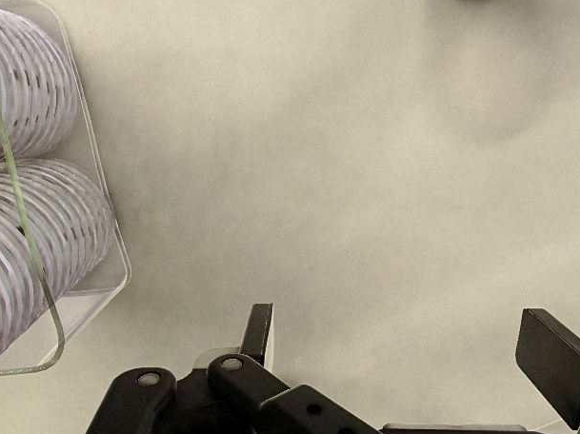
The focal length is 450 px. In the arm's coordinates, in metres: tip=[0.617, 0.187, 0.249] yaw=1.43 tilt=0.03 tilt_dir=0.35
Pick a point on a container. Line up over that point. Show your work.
Container: pixel (16, 31)
Where the gripper would land: (346, 211)
Error right in the picture ≈ -0.181 m
Error up in the picture ≈ 0.105 m
Picture right, in the arm's axes = (cos(yaw), sin(yaw)) = (cos(1.43), sin(1.43)) = (0.140, 0.990)
Picture up, in the arm's axes = (-sin(yaw), cos(yaw)) = (-0.990, 0.140)
Move = error right × picture right + error up × picture up = -0.181 × (0.140, 0.990) + 0.105 × (-0.990, 0.140) = (-0.129, -0.164) m
Goal = tip + move = (0.617, 0.187) + (-0.129, -0.164) = (0.488, 0.023) m
Length of the move = √((-0.129)² + (-0.164)²) = 0.209 m
Lined up before the move (within 0.02 m)? 0.209 ≥ 0.02, so no
